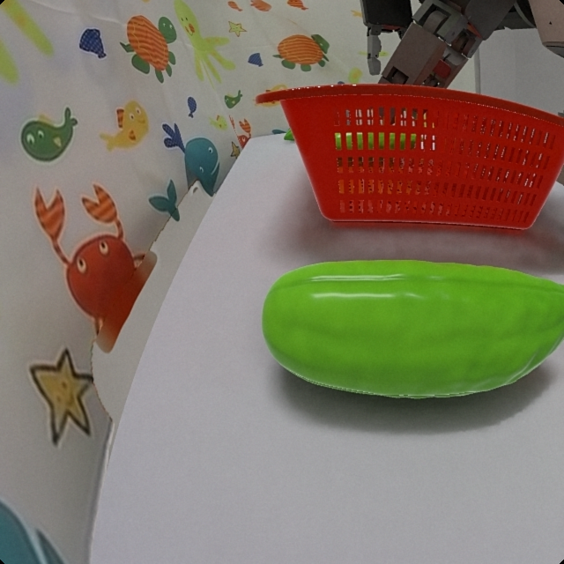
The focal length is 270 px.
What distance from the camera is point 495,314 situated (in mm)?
63

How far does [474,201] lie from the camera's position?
162 mm

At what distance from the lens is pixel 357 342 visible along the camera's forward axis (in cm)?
7.4

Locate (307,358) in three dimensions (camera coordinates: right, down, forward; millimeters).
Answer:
(7, 23, 79)

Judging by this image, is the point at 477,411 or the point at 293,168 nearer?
the point at 477,411

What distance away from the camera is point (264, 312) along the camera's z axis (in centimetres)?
9.1

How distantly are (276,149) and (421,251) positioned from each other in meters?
0.45

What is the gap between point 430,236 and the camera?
18.5cm

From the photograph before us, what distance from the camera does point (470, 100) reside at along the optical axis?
9.9cm

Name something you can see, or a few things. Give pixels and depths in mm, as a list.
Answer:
- red plastic basket (397, 198): 179 mm
- green bitter melon (359, 332): 73 mm

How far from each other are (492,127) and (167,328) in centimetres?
38.6

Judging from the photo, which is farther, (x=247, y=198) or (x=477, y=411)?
(x=247, y=198)

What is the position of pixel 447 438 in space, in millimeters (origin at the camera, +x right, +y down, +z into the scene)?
(62, 58, 77)

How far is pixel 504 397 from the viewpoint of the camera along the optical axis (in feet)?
0.27

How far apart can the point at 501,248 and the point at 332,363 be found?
0.600ft

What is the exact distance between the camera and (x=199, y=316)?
15.0cm

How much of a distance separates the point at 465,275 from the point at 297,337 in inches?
2.26
